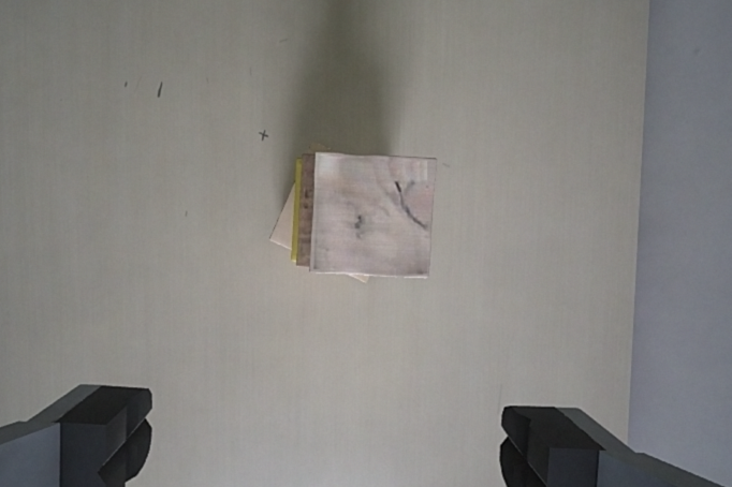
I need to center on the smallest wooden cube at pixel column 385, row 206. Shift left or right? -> right
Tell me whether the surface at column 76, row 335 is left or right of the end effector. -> left
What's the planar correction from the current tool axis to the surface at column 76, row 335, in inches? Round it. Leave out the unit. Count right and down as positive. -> (-10, 3)
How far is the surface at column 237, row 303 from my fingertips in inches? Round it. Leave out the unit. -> 11
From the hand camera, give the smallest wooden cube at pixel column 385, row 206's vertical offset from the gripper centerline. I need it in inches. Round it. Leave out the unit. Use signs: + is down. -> -2
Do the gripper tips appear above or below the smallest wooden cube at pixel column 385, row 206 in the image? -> below
